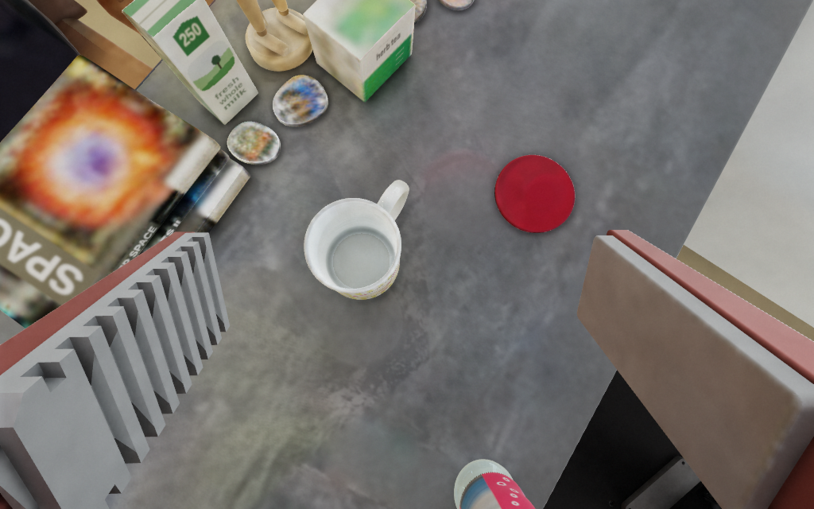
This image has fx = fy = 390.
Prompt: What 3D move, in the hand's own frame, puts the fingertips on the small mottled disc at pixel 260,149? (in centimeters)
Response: left by 14.6 cm / down by 3.8 cm / forward by 36.4 cm

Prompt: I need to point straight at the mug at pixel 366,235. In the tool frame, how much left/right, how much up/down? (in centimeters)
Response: left by 3.2 cm / down by 11.8 cm

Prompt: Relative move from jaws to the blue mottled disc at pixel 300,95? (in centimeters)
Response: left by 10.5 cm / up by 1.3 cm / forward by 40.0 cm

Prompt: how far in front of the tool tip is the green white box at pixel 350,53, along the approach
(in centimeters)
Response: approx. 34.9 cm

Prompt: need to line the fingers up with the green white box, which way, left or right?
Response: left

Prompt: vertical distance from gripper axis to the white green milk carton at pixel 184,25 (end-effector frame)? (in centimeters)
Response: up by 7.0 cm

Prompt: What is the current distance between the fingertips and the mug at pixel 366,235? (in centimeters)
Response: approx. 33.3 cm

